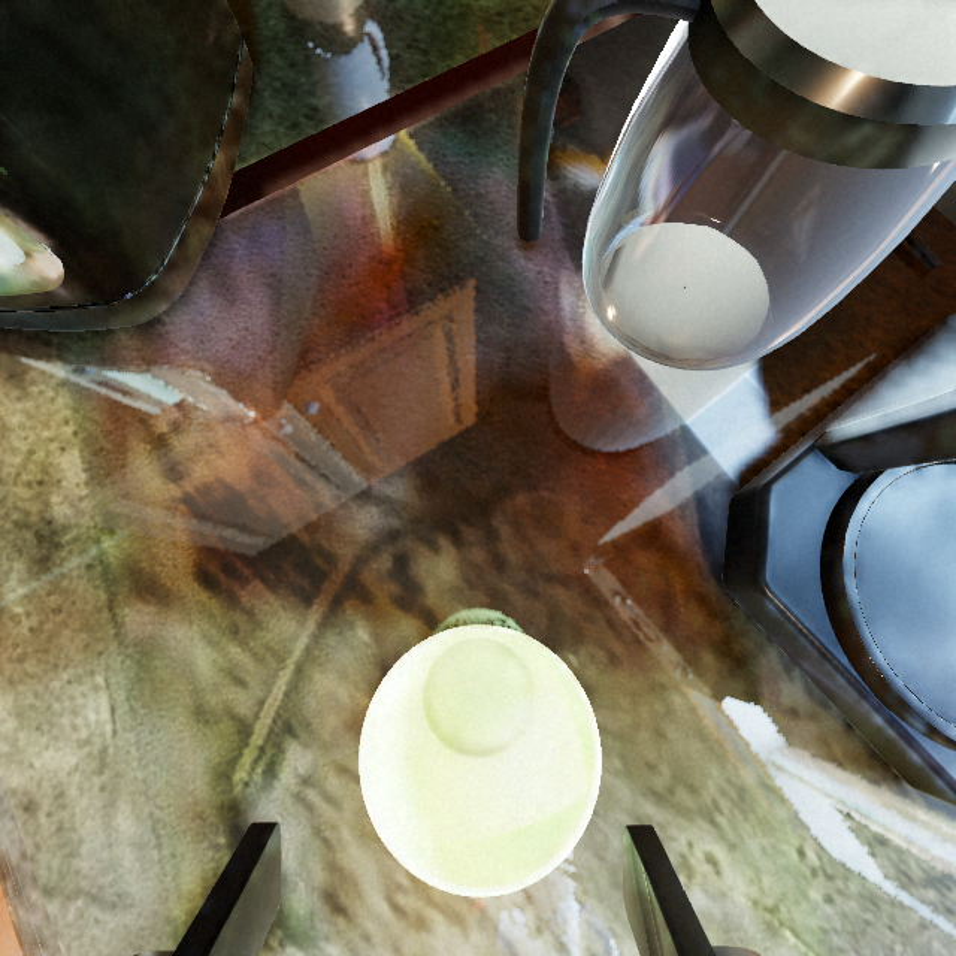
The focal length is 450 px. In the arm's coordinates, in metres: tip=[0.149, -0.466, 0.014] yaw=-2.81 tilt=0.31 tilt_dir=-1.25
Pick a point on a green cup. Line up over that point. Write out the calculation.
Green cup: pixel (516, 744)
Where the gripper would land: (465, 721)
Gap right in the picture ≈ 0.025 m
Gap up in the picture ≈ -0.008 m
Picture right, in the arm's axes = (cos(yaw), sin(yaw)) = (cos(-2.81), sin(-2.81)) = (-0.946, -0.326)
Picture up, in the arm's axes = (-sin(yaw), cos(yaw)) = (0.326, -0.946)
Move = gap right × picture right + gap up × picture up = 0.025 × (-0.946, -0.326) + (-0.008) × (0.326, -0.946) = (-0.026, -0.001) m
New position = tip + move = (0.149, -0.466) + (-0.026, -0.001) = (0.123, -0.467) m
Distance to move = √((-0.026)² + (-0.001)²) = 0.026 m
Lined up before the move (within 0.02 m)? 0.026 ≥ 0.02, so no
